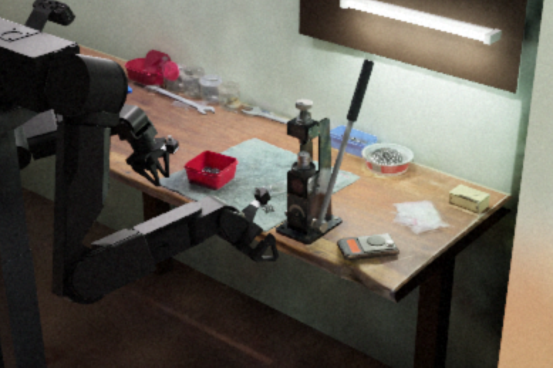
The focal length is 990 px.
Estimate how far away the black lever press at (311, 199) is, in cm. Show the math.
Actual size ≈ 31.4 cm
Opposite edges: (307, 244), (320, 120)
Apparent size = sqrt((320 - 307)^2 + (244 - 120)^2) = 125 px
Depth = focal length * actual size / apparent size = 990 * 31.4 / 125 = 248.7 cm
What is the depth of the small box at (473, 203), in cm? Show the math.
Actual size ≈ 10.6 cm
Opposite edges: (449, 202), (489, 205)
Apparent size = sqrt((489 - 449)^2 + (205 - 202)^2) = 40 px
Depth = focal length * actual size / apparent size = 990 * 10.6 / 40 = 262.4 cm
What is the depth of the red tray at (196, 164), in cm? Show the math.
Actual size ≈ 13.7 cm
Opposite edges: (186, 163), (234, 176)
Apparent size = sqrt((234 - 186)^2 + (176 - 163)^2) = 50 px
Depth = focal length * actual size / apparent size = 990 * 13.7 / 50 = 271.3 cm
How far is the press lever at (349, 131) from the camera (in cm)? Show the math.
Actual size ≈ 44.0 cm
Opposite edges: (318, 231), (371, 61)
Apparent size = sqrt((371 - 318)^2 + (231 - 61)^2) = 178 px
Depth = focal length * actual size / apparent size = 990 * 44.0 / 178 = 244.7 cm
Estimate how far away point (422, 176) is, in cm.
280.3
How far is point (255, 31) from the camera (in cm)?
310.0
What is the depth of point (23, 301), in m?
2.12
